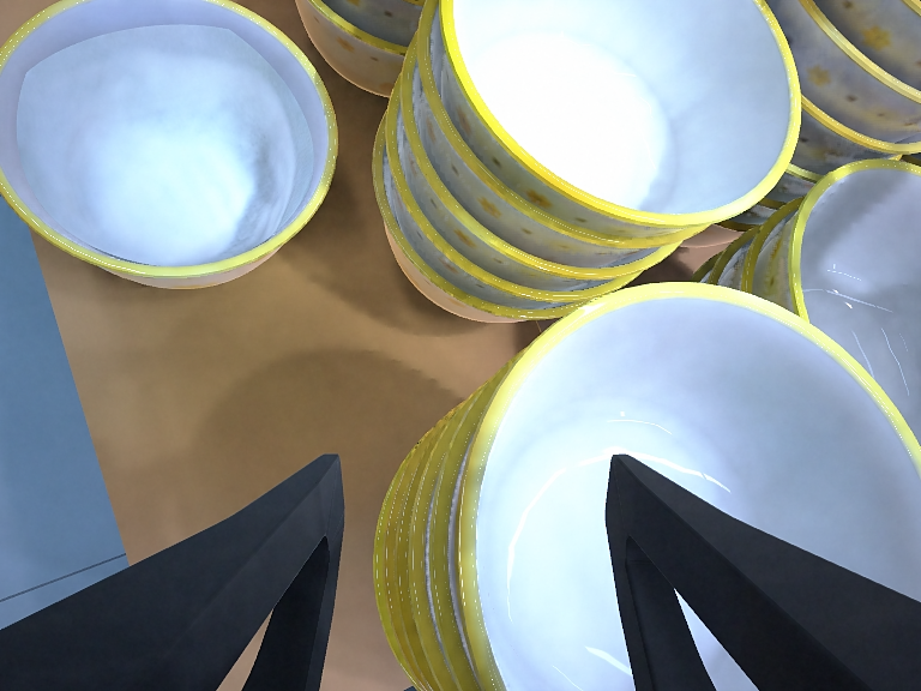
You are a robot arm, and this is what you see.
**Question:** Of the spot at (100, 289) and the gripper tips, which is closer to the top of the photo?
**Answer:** The spot at (100, 289)

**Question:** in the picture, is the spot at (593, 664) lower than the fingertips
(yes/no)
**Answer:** Yes

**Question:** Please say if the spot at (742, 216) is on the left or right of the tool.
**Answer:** Right

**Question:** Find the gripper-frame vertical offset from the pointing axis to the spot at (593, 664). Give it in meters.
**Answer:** 0.081 meters down

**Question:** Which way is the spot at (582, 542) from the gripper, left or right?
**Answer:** Right

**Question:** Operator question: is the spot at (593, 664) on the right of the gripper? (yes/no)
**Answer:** Yes

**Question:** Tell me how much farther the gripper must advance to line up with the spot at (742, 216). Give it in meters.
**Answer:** Approx. 0.203 meters

